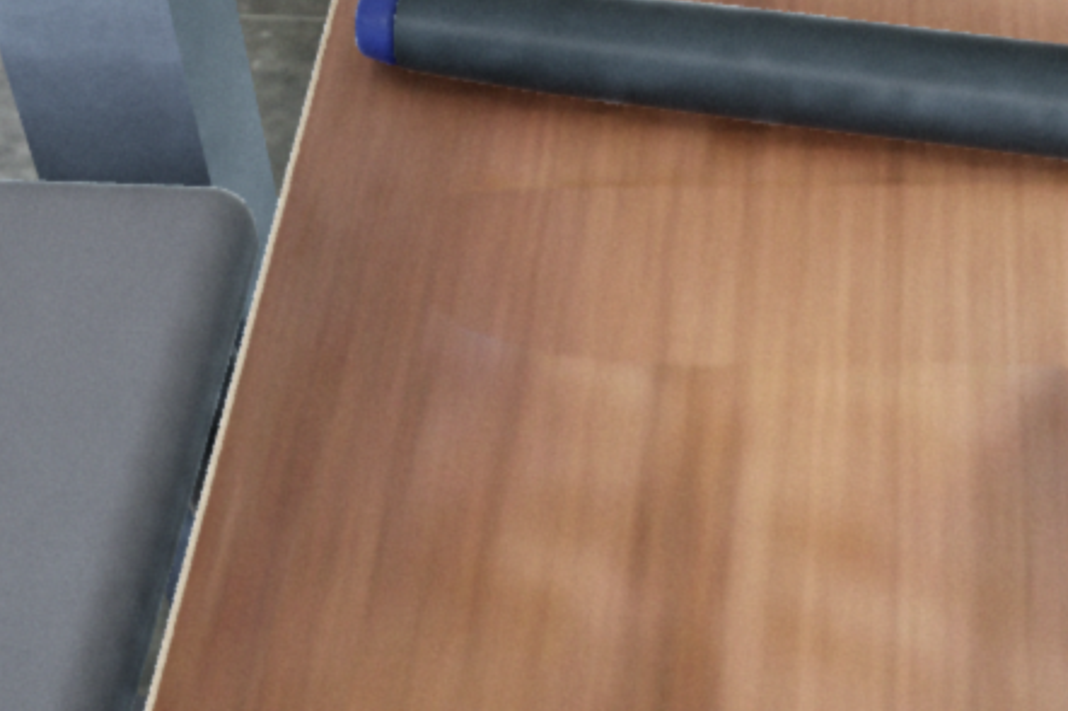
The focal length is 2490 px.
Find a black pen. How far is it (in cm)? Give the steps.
Location: (651, 35)
Edge pixels: (776, 125), (790, 12)
Size in pixels = √((790 - 776)² + (125 - 12)²) = 114 px
Real size ≈ 1.2 cm
Depth = focal length × real size / size in pixels = 2490 × 1.2 / 114 = 26.2 cm
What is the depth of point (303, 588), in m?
0.233
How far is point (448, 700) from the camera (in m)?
0.224
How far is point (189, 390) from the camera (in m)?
0.640
